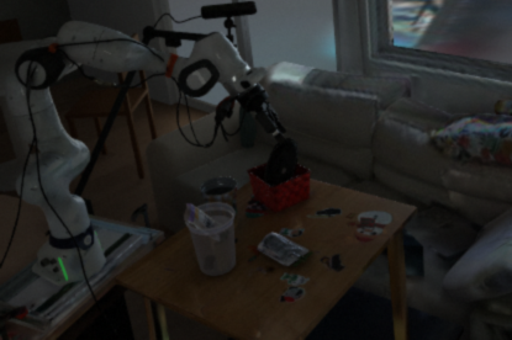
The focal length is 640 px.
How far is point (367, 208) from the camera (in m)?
1.715
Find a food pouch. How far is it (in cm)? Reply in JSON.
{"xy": [272, 240], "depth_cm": 156.6}
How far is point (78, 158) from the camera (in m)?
1.821
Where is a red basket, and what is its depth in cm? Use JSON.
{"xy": [290, 192], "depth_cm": 173.4}
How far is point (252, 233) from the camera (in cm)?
164.8
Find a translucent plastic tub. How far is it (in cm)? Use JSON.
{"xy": [222, 251], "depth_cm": 147.1}
